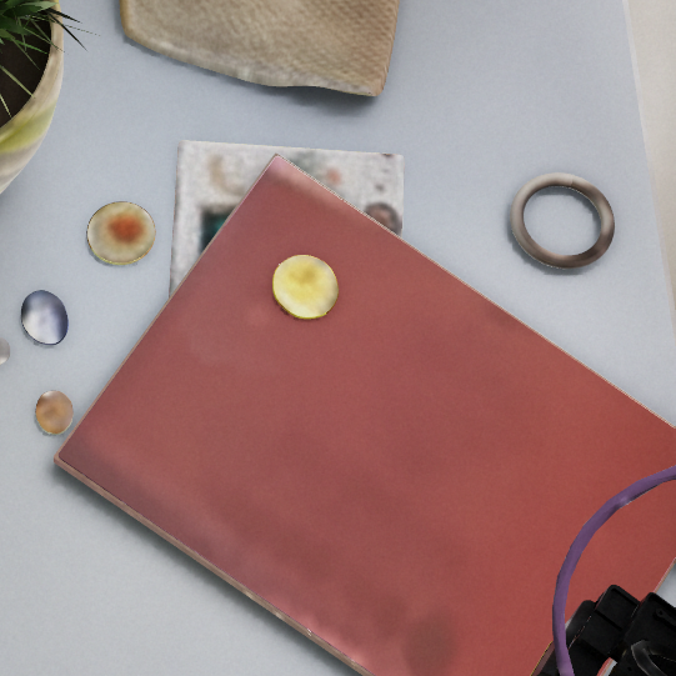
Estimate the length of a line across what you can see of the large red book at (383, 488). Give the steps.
Actual size ≈ 26.3 cm
Edges: (289, 625), (507, 310)
Size in the image = √((507 - 289)² + (625 - 310)²) = 383 px
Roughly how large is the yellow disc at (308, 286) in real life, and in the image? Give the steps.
Actual size ≈ 4.4 cm
Edges: (272, 286), (338, 286)
Size in the image = 338 - 272 = 66 px
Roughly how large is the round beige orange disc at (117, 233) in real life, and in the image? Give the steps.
Actual size ≈ 4.7 cm
Edges: (86, 233), (155, 233)
Size in the image = 155 - 86 = 69 px
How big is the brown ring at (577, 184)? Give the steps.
Actual size ≈ 7.4 cm
Edges: (510, 220), (614, 220)
Size in the image = 614 - 510 = 104 px
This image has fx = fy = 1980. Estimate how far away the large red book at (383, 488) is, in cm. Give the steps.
Depth = focal length · actual size / size in the image = 1980 · 26.3 / 383 = 136.0 cm
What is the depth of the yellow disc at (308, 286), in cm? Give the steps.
Depth = focal length · actual size / size in the image = 1980 · 4.4 / 66 = 132.0 cm
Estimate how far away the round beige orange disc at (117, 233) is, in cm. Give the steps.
Depth = focal length · actual size / size in the image = 1980 · 4.7 / 69 = 134.9 cm
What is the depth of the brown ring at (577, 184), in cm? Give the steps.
Depth = focal length · actual size / size in the image = 1980 · 7.4 / 104 = 140.9 cm
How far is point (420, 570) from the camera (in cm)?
128.1
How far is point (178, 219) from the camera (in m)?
1.35
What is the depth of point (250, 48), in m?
1.38
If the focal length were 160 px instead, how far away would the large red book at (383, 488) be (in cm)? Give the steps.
Depth = focal length · actual size / size in the image = 160 · 26.3 / 383 = 11.0 cm
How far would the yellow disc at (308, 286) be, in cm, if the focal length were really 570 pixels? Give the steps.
Depth = focal length · actual size / size in the image = 570 · 4.4 / 66 = 38.0 cm
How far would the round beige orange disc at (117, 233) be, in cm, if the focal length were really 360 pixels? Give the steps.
Depth = focal length · actual size / size in the image = 360 · 4.7 / 69 = 24.5 cm
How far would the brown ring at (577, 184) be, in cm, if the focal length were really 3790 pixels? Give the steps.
Depth = focal length · actual size / size in the image = 3790 · 7.4 / 104 = 269.7 cm
